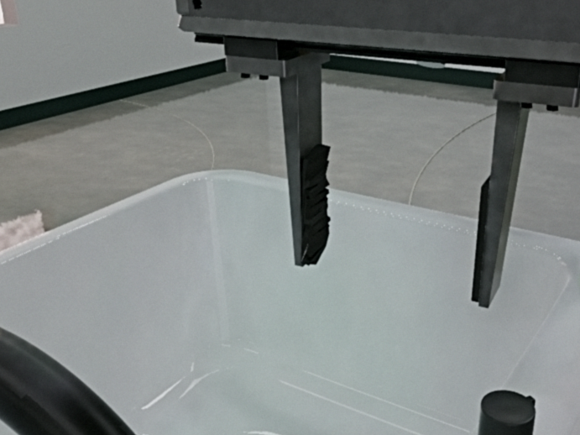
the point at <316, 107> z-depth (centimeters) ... 27
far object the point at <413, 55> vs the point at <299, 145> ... point at <299, 145>
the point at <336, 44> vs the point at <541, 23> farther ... point at <336, 44>
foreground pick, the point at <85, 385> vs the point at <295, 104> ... point at <85, 385>
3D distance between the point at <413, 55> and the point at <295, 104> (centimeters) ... 5
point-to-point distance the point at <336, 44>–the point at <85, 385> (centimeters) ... 14
